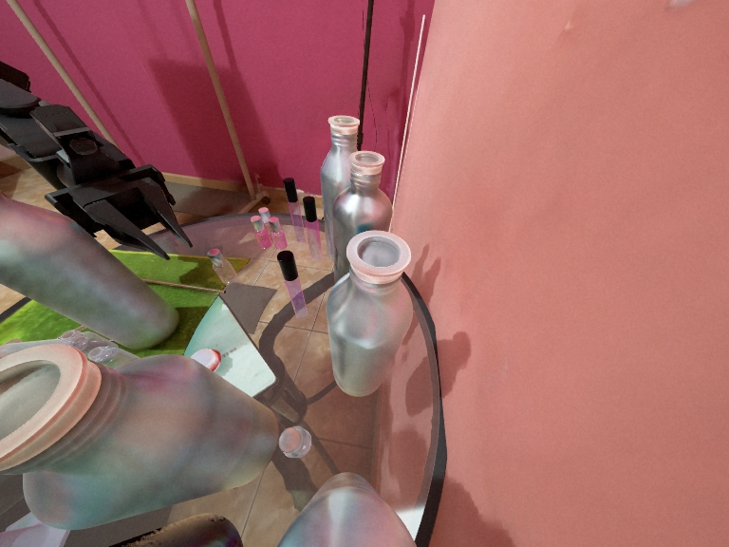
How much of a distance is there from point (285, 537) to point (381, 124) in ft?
5.278

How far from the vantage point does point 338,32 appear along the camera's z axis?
106.4 centimetres

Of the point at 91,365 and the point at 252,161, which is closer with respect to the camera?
the point at 91,365

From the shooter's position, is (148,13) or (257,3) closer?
(257,3)

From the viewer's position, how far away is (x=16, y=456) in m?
0.061

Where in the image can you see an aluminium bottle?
[62, 264]

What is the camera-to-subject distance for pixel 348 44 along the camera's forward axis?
1088mm

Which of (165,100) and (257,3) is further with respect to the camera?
(165,100)

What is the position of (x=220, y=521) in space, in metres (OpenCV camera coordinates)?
(-0.120, 0.207, 0.179)

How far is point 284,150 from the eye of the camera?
4.990 feet

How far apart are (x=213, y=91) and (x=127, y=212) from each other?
1593mm

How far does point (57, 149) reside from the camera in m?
0.247

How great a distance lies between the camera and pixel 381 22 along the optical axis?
101.9 centimetres

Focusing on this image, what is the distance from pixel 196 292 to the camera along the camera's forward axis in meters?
0.336

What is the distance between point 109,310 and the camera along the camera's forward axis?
0.220 meters

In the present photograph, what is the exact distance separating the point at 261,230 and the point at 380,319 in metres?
0.332

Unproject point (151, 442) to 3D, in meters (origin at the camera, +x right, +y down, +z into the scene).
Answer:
(-0.088, 0.070, 0.089)

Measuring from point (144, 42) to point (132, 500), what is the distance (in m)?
2.109
